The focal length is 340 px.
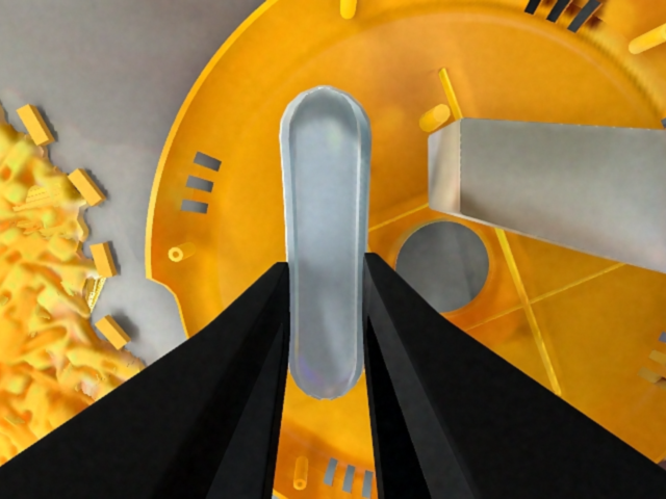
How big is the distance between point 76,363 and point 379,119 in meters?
0.139

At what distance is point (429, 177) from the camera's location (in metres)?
0.112

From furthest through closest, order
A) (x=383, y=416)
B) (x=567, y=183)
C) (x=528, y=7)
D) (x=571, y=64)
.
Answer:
(x=528, y=7) → (x=571, y=64) → (x=567, y=183) → (x=383, y=416)

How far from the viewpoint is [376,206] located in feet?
0.380

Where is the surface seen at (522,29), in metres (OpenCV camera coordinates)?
(0.060, -0.070, 0.107)

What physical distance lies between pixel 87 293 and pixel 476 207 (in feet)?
0.436

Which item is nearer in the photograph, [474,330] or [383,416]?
[383,416]

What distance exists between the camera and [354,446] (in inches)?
5.20

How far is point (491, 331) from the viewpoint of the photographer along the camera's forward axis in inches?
4.89

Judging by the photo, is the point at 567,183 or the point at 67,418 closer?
the point at 567,183

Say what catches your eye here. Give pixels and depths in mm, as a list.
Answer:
- pale plastic strip (312, 137): 74 mm
- grey angled block (605, 215): 88 mm

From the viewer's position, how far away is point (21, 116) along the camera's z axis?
109mm

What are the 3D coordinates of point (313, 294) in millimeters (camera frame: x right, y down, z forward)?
(-5, 12, 86)

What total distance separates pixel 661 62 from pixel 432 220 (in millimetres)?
83

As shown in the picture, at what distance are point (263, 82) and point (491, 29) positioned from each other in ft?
0.243

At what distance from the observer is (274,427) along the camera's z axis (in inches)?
2.62

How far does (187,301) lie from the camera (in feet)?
0.379

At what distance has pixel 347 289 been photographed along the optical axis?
0.280ft
